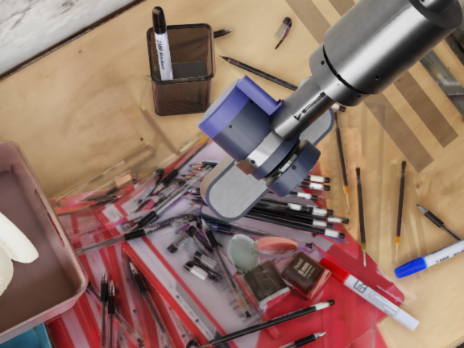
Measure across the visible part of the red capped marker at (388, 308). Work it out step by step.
Actual span ~ 9.9 cm
Edge pixels: (345, 278), (416, 327)
Apparent span = sqrt((416 - 345)**2 + (327 - 278)**2) = 86 px
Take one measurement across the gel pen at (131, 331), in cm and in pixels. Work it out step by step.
Actual span ~ 4.7 cm
Edge pixels: (115, 314), (142, 343)
Apparent span = sqrt((142 - 115)**2 + (343 - 314)**2) = 40 px
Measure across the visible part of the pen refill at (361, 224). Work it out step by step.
Actual span ~ 12.8 cm
Edge pixels: (357, 166), (365, 266)
Apparent span = sqrt((365 - 357)**2 + (266 - 166)**2) = 100 px
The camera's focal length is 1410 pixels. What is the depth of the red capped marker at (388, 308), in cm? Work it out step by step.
Distance from the camera = focal length * actual span / apparent span = 1410 * 9.9 / 86 = 162.3 cm
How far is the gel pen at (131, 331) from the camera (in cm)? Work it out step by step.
Distance from the camera = focal length * actual span / apparent span = 1410 * 4.7 / 40 = 165.7 cm
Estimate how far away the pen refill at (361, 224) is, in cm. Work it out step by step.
Distance from the camera = focal length * actual span / apparent span = 1410 * 12.8 / 100 = 180.5 cm
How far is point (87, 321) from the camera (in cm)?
166.1
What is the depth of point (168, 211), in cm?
170.3
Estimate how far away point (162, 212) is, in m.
1.703
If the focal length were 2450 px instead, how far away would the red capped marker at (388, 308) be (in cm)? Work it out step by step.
Distance from the camera = focal length * actual span / apparent span = 2450 * 9.9 / 86 = 282.0 cm
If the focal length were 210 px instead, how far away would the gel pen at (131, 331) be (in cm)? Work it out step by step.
Distance from the camera = focal length * actual span / apparent span = 210 * 4.7 / 40 = 24.7 cm
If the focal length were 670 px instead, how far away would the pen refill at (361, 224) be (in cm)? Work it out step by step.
Distance from the camera = focal length * actual span / apparent span = 670 * 12.8 / 100 = 85.8 cm
